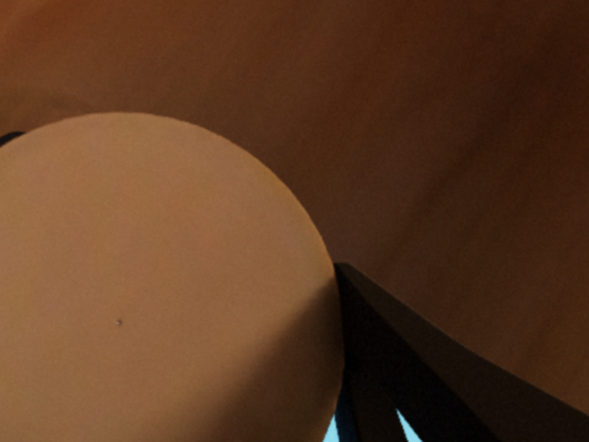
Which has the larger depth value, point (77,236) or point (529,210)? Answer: point (529,210)
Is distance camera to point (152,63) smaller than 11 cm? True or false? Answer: false
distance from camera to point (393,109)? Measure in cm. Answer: roughly 25.5 cm
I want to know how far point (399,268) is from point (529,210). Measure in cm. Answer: roughly 4.7 cm
